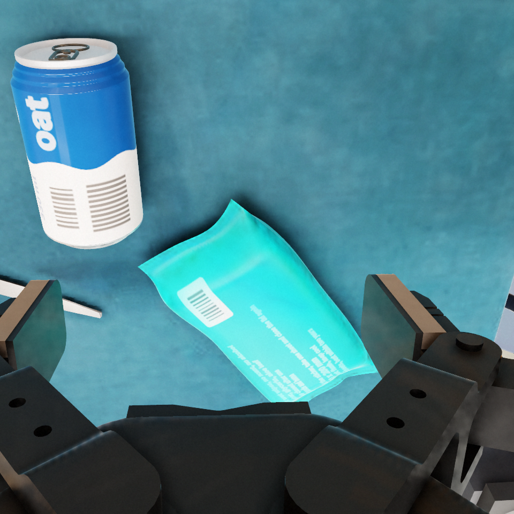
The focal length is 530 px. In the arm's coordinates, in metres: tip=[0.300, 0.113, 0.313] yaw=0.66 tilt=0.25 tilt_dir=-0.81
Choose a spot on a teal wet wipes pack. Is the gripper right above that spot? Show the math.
Teal wet wipes pack: pixel (248, 303)
Going straight down, the gripper lands at: (199, 84)
Offset right in the image ≈ 0.031 m
Offset up in the image ≈ -0.147 m
Image right, in the arm's axes = (cos(yaw), sin(yaw)) = (cos(0.66), sin(0.66)) = (0.790, 0.613)
Image up, in the arm's axes = (-sin(yaw), cos(yaw)) = (-0.613, 0.790)
Move = offset right × image right + offset up × image up = 0.031 × (0.790, 0.613) + (-0.147) × (-0.613, 0.790) = (0.115, -0.097) m
New position = tip + move = (0.300, 0.113) + (0.115, -0.097) = (0.415, 0.016) m
Length of the move = √(0.115² + (-0.097)²) = 0.150 m
Lined up (within 0.02 m)? 0.150 ≥ 0.02, so no
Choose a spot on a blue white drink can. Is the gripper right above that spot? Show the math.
Blue white drink can: pixel (71, 119)
Going straight down, the gripper lands at: (199, 84)
Offset right in the image ≈ -0.070 m
Offset up in the image ≈ 0.001 m
Image right, in the arm's axes = (cos(yaw), sin(yaw)) = (cos(0.66), sin(0.66)) = (0.790, 0.613)
Image up, in the arm's axes = (-sin(yaw), cos(yaw)) = (-0.613, 0.790)
Move = offset right × image right + offset up × image up = -0.070 × (0.790, 0.613) + 0.001 × (-0.613, 0.790) = (-0.056, -0.042) m
New position = tip + move = (0.300, 0.113) + (-0.056, -0.042) = (0.244, 0.071) m
Length of the move = √((-0.056)² + (-0.042)²) = 0.070 m
Lined up (within 0.02 m)? 0.070 ≥ 0.02, so no
